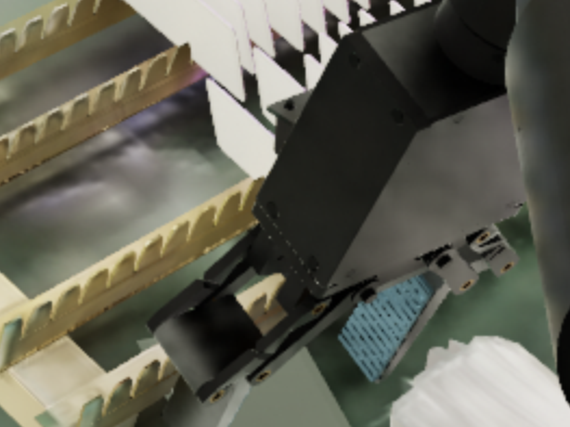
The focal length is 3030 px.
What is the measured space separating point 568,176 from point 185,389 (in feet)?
1.489

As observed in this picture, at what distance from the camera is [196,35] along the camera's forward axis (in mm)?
1179

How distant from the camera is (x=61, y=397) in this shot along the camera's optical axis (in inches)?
42.57

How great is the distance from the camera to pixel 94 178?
119.0 centimetres

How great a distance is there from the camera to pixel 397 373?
115.6 cm

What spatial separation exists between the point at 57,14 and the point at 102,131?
0.050 metres

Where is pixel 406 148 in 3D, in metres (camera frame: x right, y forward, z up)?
(0.037, 0.926, 0.020)

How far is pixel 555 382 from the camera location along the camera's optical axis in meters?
1.148

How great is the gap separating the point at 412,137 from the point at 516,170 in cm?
9.0

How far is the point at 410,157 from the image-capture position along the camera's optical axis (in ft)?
3.064

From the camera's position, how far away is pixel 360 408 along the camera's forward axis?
1138 millimetres

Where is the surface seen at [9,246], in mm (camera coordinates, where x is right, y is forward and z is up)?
(-104, 1154, -12)

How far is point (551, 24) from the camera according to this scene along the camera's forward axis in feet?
2.183

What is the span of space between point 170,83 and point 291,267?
0.635ft
